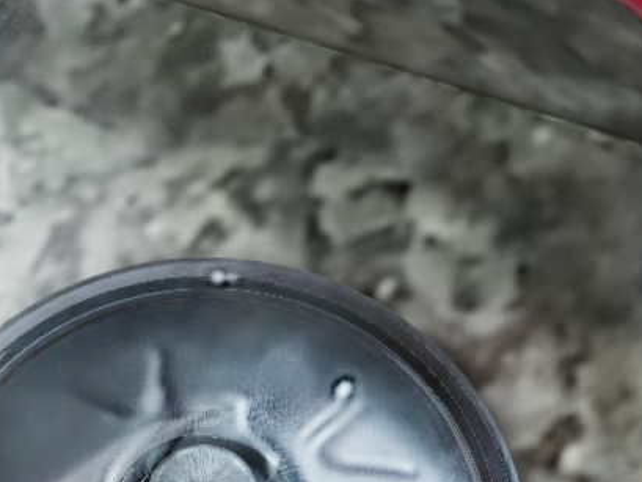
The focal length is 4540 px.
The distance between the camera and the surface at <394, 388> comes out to 0.957 m.
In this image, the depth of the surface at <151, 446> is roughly 0.945 m.
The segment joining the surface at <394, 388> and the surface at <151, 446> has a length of 0.054 m.
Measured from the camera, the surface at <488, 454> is 0.952 m away.
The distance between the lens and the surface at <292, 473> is 0.942 m.
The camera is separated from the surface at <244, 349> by 0.959 m.
